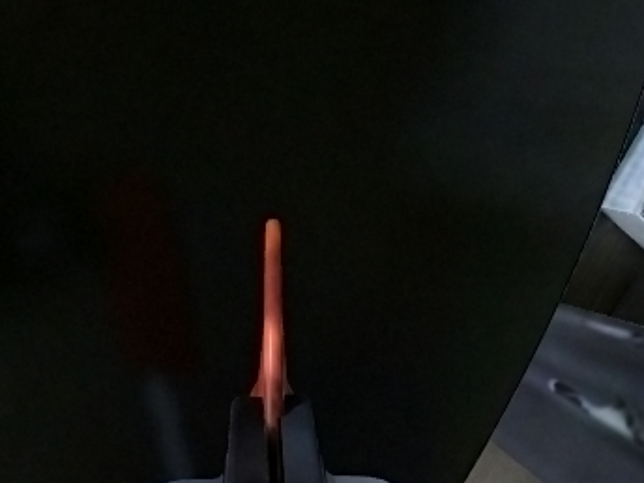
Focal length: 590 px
[request] Is the spot at [249, 424] more distant from the camera than 7 cm?
[reply] yes
[request] Estimate depth: the spot at [167, 186].
[reply] That's 17.3 cm.
[request] What distance is the spot at [29, 14] from the camera at?
[reply] 14.4 cm or so.
[request] From the camera, how far is the spot at [47, 470]?
[reply] I'd say 17.4 cm.
[request] Need depth of the spot at [457, 382] from the camera.
[reply] It's roughly 26.4 cm from the lens.
[request] How far is the spot at [249, 424] away from the spot at [287, 236]?
[reply] About 10.2 cm, straight-line.
[request] From this vantage point, how far off is the spot at [43, 294]?
[reply] Roughly 16.1 cm from the viewpoint.
[request] Give the 3D distance separating the spot at [29, 14] and the spot at [47, 470].
[reply] About 13.4 cm.
